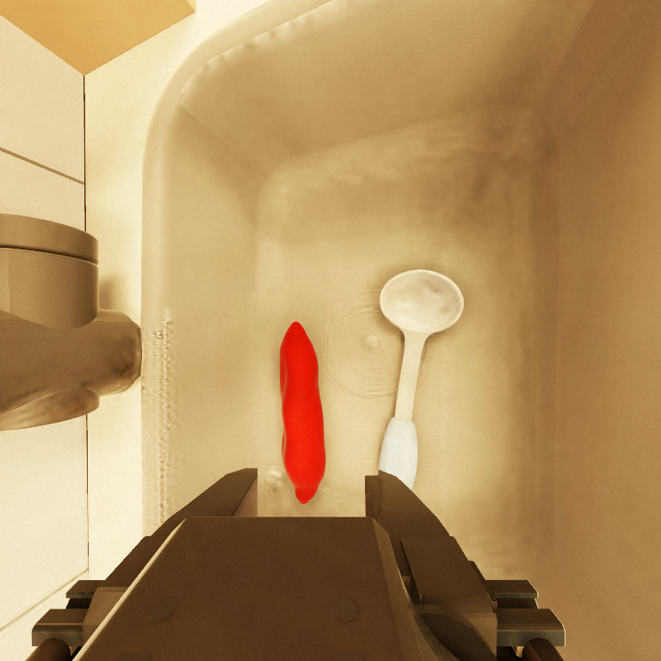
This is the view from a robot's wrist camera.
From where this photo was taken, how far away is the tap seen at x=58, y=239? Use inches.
3.6
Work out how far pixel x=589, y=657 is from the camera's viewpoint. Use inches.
3.3
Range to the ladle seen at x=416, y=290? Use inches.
5.4
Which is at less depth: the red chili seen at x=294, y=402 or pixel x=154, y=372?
pixel x=154, y=372
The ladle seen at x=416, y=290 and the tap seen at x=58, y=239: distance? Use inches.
5.7
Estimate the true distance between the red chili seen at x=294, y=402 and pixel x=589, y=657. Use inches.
5.2
